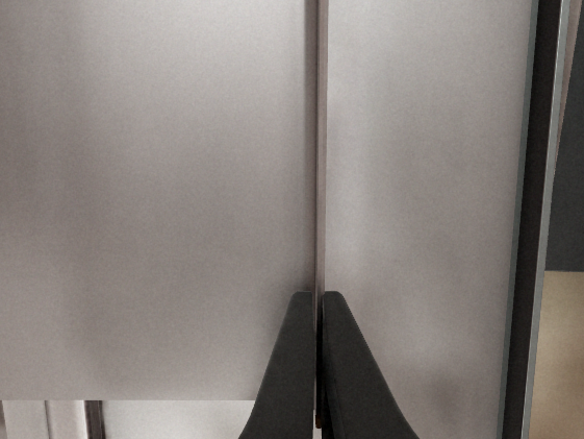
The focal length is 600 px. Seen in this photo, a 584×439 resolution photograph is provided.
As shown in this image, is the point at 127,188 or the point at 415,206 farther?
the point at 415,206

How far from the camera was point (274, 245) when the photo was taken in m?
0.11

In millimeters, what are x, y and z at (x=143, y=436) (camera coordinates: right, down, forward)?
(-61, 88, 245)

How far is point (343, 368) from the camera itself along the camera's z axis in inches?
3.21

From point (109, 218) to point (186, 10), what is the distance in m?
0.04

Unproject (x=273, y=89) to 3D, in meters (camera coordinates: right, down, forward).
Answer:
(-0.003, -0.022, 0.102)

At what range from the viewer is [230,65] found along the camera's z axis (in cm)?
10.1

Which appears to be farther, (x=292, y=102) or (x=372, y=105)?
(x=372, y=105)

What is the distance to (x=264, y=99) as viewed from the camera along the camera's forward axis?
0.10m

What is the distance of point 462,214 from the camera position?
226 millimetres

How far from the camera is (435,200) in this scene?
22.4 cm

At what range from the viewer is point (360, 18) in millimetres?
210

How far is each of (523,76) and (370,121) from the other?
0.06 metres

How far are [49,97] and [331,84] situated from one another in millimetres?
127

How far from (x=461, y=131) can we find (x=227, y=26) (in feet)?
0.46

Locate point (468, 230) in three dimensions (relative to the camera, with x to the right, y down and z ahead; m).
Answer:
(0.066, 0.004, 0.227)

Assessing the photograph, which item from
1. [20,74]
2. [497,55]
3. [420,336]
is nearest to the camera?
[20,74]

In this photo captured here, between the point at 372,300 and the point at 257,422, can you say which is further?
the point at 372,300

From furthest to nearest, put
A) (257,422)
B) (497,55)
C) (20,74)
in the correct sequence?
(497,55)
(20,74)
(257,422)

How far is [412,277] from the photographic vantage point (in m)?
0.23

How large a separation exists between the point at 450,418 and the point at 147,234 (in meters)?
0.18

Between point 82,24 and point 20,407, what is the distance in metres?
0.19

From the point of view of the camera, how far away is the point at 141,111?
10.3cm
